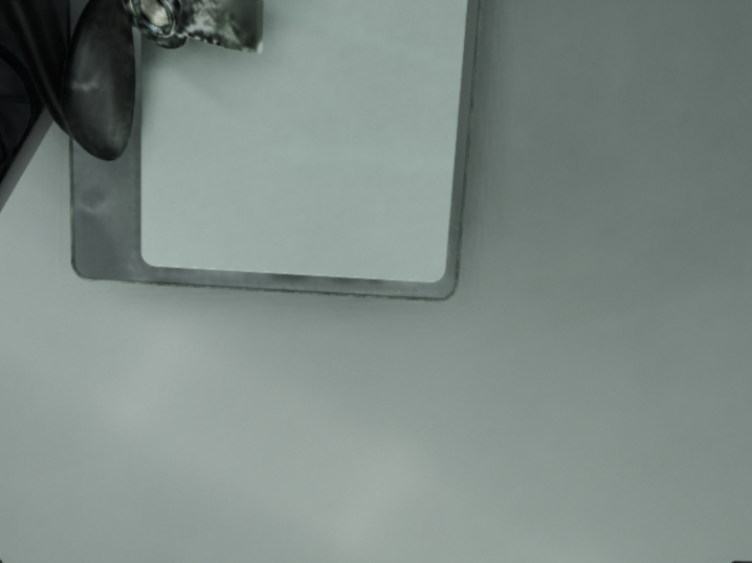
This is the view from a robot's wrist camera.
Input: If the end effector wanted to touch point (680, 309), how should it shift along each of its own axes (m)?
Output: Right 0.062 m / up 0.009 m / forward 0.068 m
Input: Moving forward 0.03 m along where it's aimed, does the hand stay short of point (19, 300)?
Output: Yes
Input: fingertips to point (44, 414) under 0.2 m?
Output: Yes
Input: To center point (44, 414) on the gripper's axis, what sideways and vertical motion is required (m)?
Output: Left 0.064 m / down 0.015 m
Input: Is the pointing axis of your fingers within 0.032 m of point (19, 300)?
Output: No
